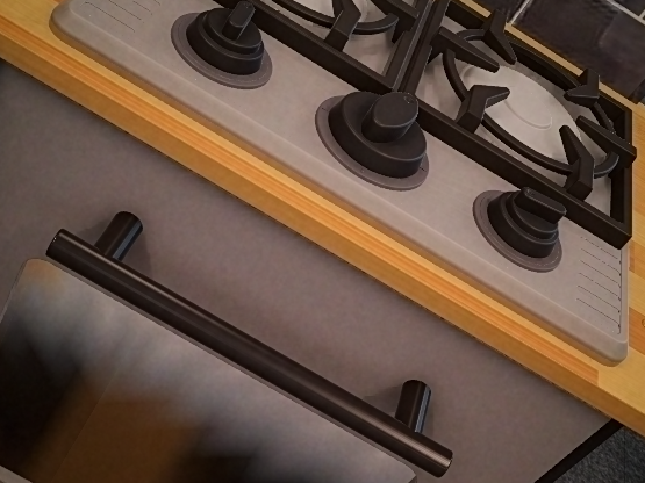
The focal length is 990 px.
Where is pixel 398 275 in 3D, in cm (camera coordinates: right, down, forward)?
(3.2, 1.5, 41.9)

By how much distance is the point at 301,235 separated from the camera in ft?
1.40

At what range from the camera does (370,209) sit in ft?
1.39

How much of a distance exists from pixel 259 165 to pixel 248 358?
0.271 ft

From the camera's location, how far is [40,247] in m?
0.47

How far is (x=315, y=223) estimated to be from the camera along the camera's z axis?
41.3cm

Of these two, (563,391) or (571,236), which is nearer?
(563,391)

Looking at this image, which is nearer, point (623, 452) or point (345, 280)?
point (345, 280)

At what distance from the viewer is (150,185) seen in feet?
1.41

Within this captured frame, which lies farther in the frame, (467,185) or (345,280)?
(467,185)

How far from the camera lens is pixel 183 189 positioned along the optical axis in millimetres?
427

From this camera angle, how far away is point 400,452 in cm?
43.2

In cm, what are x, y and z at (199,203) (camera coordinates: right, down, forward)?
(-5.4, -1.6, 42.9)

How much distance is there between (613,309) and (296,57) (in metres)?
0.19

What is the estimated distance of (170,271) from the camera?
45.7cm

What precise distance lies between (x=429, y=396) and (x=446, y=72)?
0.16m

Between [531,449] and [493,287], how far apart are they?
9.1cm
